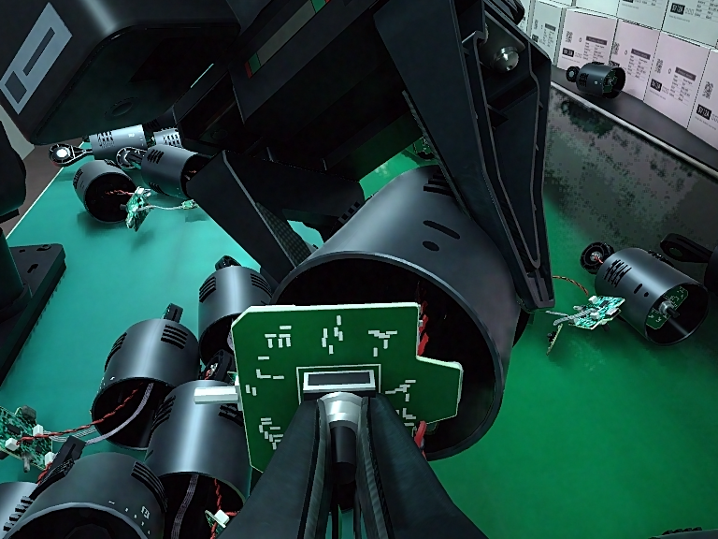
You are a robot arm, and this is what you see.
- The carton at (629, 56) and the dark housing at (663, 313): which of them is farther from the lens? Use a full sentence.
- Of the pair the carton at (629, 56) and the dark housing at (663, 313), the one farther out is the carton.
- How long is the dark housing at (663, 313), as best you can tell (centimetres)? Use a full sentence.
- Physically, the dark housing at (663, 313) is about 11.7 cm in length.
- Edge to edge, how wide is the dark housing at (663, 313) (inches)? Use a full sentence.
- The dark housing at (663, 313) has a width of 2.4 in.
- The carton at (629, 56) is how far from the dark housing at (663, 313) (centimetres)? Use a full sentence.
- The distance from the dark housing at (663, 313) to the carton at (629, 56) is 79.0 cm.
